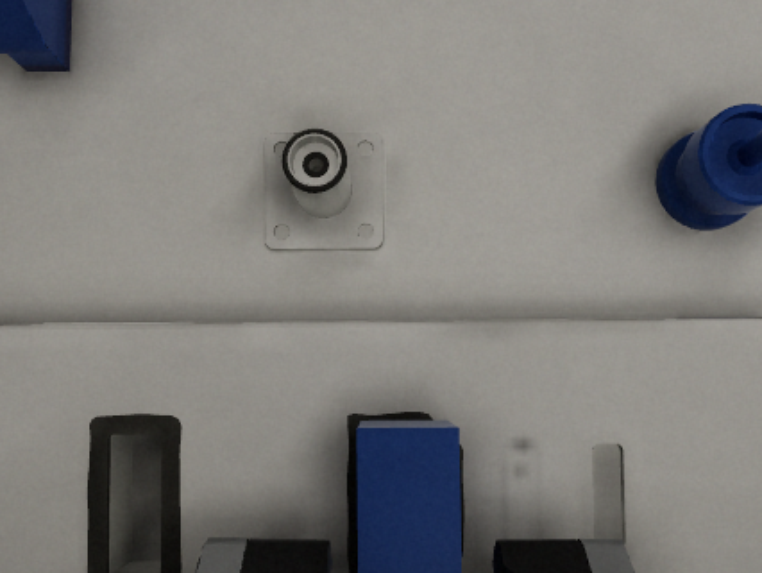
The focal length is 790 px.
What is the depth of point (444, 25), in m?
0.120
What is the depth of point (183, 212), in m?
0.119
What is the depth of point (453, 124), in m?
0.119
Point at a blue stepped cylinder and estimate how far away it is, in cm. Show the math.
Location: (718, 172)
Endpoints: (704, 125), (752, 210)
Apparent size = √((752 - 704)² + (210 - 125)²) = 98 px
Actual size ≈ 1.3 cm
Distance from the camera = focal length × actual size / apparent size = 790 × 1.3 / 98 = 10.5 cm
